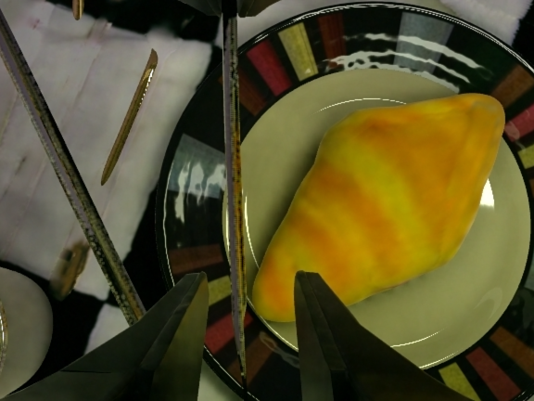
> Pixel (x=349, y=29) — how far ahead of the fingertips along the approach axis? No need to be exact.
19 centimetres.
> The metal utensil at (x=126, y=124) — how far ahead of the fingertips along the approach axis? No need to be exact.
16 centimetres.
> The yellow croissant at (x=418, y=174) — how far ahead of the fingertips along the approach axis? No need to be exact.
10 centimetres.
